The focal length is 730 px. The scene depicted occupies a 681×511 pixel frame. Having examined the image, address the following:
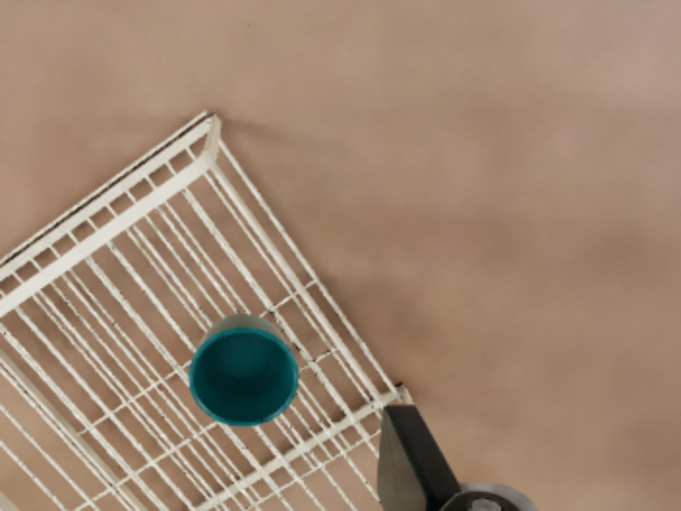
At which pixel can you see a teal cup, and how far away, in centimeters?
(246, 368), 46.1 centimeters

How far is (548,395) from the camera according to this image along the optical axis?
682mm

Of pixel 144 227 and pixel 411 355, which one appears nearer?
pixel 144 227

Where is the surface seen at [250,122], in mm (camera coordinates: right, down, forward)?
(-71, -103, 569)

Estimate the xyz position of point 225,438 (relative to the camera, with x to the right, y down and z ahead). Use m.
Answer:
(-0.106, 0.169, 0.654)

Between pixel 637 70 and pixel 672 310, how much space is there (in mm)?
211

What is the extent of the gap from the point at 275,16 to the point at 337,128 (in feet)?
0.314

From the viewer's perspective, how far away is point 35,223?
569 millimetres

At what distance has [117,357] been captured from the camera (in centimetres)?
61.4

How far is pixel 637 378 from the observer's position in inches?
27.07

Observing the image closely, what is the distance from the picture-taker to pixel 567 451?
0.704m

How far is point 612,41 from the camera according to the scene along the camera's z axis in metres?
0.590

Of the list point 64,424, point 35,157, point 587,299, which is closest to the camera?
point 35,157

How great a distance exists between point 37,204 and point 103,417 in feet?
0.629

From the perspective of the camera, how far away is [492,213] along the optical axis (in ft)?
2.034

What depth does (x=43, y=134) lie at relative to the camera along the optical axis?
54.9 cm

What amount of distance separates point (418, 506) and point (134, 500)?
1.902 feet

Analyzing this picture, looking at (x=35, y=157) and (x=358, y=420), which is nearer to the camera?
(x=35, y=157)

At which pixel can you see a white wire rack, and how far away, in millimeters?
(153, 200), 402 millimeters
